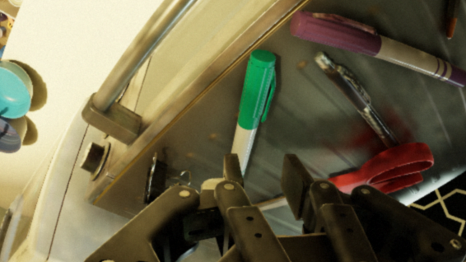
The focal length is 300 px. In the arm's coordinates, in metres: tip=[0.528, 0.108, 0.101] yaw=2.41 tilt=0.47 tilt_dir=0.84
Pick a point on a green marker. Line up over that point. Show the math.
Green marker: at (258, 68)
Spot straight below the gripper: (251, 123)
Offset right in the image ≈ -0.001 m
Offset up in the image ≈ 0.043 m
Image right, in the arm's axes = (cos(yaw), sin(yaw)) = (cos(2.41), sin(2.41)) = (-0.744, 0.668)
Image up, in the arm's axes = (-sin(yaw), cos(yaw)) = (-0.668, -0.744)
Move = offset right × image right + offset up × image up = -0.001 × (-0.744, 0.668) + 0.043 × (-0.668, -0.744) = (-0.028, -0.033) m
Goal = tip + move = (0.528, 0.108) + (-0.028, -0.033) = (0.500, 0.075) m
Distance to move = √((-0.028)² + (-0.033)²) = 0.043 m
Lined up before the move (within 0.02 m)? 0.043 ≥ 0.02, so no
